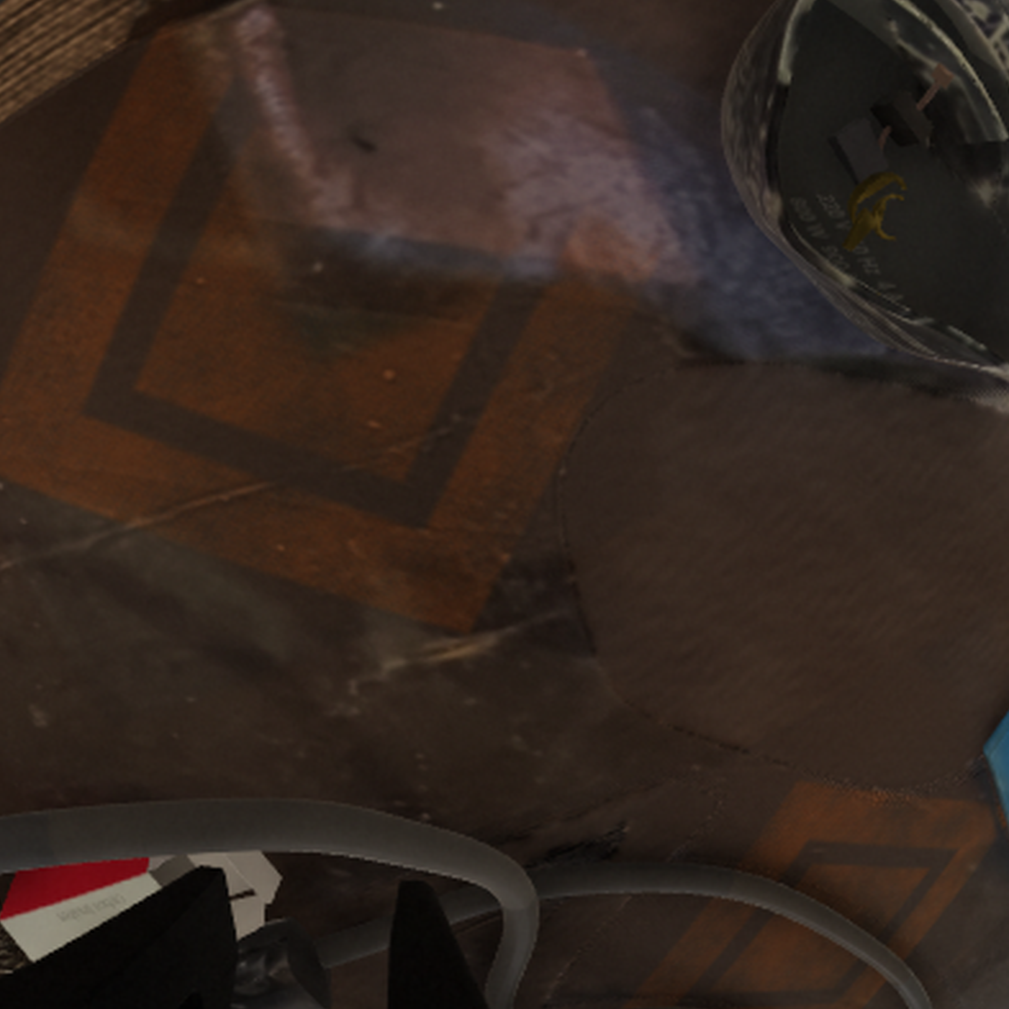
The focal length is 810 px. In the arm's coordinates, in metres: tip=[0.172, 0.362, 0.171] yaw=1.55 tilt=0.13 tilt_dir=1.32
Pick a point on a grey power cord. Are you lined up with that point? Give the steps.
Grey power cord: pixel (471, 863)
Going straight down, the gripper lands at: (324, 610)
Error right in the image: about 0.026 m
Error up in the image: about -0.036 m
Image right, in the arm's axes = (cos(yaw), sin(yaw)) = (cos(1.55), sin(1.55)) = (0.021, 1.000)
Image up, in the arm's axes = (-sin(yaw), cos(yaw)) = (-1.000, 0.021)
Move = error right * image right + error up * image up = 0.026 * (0.021, 1.000) + (-0.036) * (-1.000, 0.021) = (0.037, 0.025) m
Goal = tip + move = (0.172, 0.362) + (0.037, 0.025) = (0.209, 0.387) m
Distance to move = sqrt(0.037^2 + 0.025^2) = 0.045 m
Lined up (within 0.02 m)? 0.045 >= 0.02, so no
